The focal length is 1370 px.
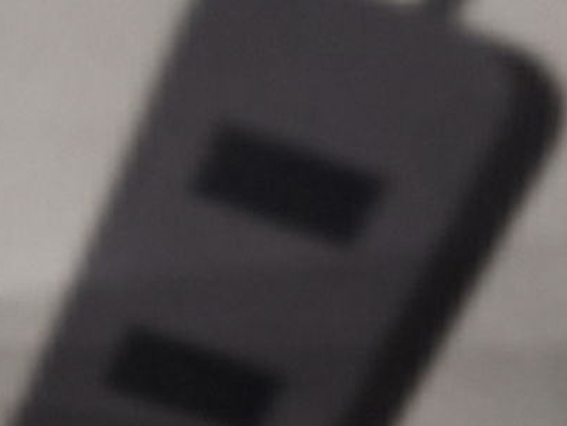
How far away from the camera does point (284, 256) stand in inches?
2.21

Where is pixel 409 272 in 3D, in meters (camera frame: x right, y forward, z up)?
(0.005, 0.057, -0.002)

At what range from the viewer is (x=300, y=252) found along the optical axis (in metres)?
0.06

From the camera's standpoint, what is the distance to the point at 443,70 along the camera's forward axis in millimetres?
53

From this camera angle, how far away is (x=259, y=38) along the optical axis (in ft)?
0.17

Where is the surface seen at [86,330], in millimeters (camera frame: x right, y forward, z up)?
(-8, 57, -5)

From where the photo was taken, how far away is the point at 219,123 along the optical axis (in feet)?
0.17

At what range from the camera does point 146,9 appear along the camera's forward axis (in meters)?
0.05

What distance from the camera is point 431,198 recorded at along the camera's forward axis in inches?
2.18

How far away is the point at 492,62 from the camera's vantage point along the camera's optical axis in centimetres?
5.3

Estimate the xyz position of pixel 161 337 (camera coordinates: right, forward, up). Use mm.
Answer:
(-5, 58, -5)

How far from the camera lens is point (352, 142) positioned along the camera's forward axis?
2.12 inches

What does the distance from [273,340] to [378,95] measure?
1.2 centimetres
